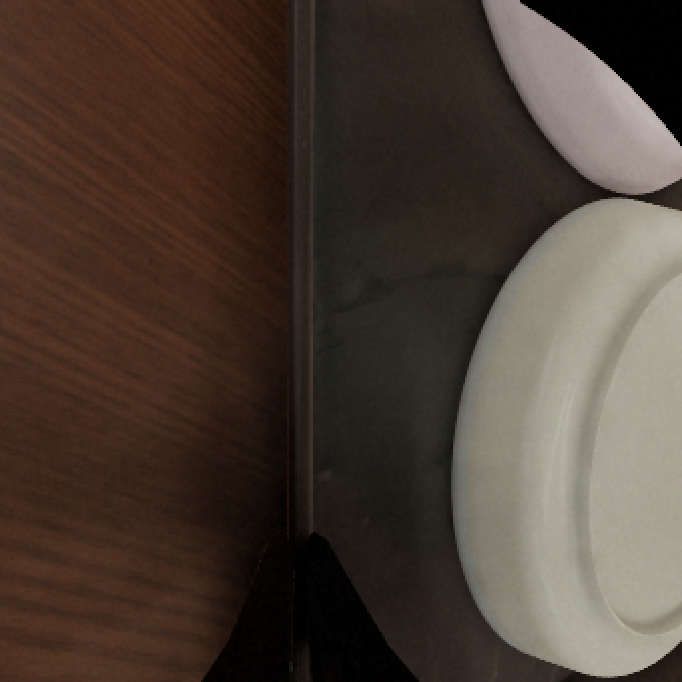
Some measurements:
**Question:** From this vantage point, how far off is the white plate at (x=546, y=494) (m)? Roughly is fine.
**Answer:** 0.13

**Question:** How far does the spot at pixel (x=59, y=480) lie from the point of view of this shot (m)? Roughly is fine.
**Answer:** 0.08

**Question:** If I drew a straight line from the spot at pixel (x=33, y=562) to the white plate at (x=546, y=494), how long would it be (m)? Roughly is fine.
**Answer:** 0.13

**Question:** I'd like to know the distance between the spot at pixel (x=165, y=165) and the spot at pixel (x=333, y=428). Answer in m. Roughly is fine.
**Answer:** 0.08

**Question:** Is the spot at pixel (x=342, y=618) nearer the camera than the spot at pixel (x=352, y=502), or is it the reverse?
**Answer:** spot at pixel (x=342, y=618)

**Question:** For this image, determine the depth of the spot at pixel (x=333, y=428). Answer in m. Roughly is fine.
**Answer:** 0.11

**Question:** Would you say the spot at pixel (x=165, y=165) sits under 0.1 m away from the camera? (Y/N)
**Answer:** Y

